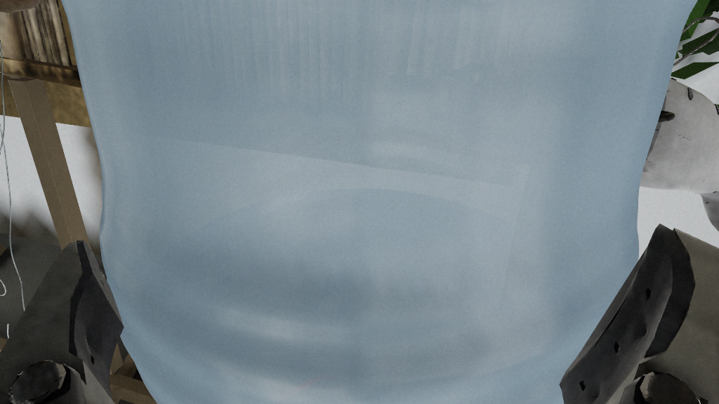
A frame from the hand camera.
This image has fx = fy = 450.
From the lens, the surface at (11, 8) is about 120.1 centimeters away.
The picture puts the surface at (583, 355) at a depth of 11.2 centimeters.
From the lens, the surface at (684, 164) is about 44.9 centimeters away.
